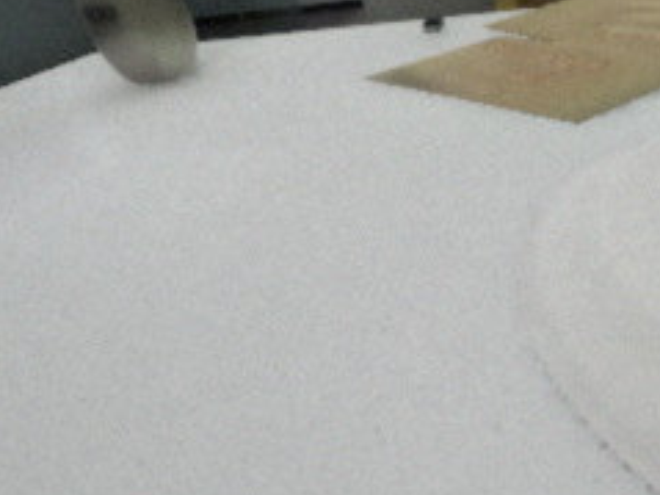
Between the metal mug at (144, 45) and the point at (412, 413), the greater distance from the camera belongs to the metal mug at (144, 45).
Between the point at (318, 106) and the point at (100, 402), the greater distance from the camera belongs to the point at (318, 106).
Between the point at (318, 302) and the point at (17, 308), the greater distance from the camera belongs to the point at (17, 308).
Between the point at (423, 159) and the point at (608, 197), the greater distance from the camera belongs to the point at (423, 159).
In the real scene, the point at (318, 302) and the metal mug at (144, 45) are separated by 0.400 meters, point to point.
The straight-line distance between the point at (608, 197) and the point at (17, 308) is 0.231 meters.
